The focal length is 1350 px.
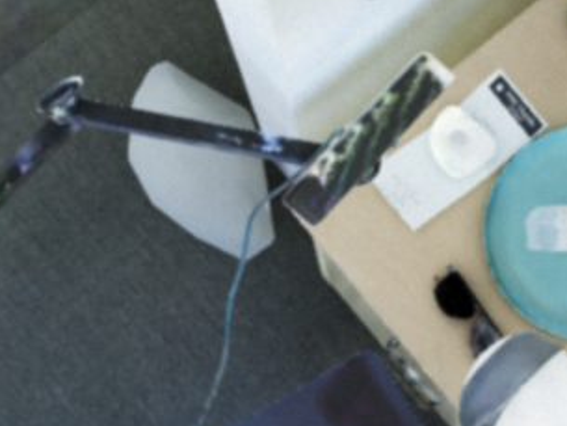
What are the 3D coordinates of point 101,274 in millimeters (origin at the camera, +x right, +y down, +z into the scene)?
(-322, 110, 2434)

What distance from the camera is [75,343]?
95.12 inches

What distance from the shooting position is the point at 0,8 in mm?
2529

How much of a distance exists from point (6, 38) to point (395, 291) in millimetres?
1166

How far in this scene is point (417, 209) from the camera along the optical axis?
1.648 metres

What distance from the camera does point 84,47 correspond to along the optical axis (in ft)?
8.222

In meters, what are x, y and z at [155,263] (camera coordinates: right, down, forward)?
(-0.227, 0.090, 2.431)

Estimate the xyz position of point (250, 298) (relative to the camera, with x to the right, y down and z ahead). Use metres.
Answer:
(-0.059, 0.152, 2.411)

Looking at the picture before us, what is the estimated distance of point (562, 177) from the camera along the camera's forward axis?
164.3cm

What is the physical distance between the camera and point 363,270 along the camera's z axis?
1642mm

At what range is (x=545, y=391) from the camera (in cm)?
107.7

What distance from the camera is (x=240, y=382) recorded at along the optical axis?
238.7 centimetres

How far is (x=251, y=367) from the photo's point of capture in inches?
94.09

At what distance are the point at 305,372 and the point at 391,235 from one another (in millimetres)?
783
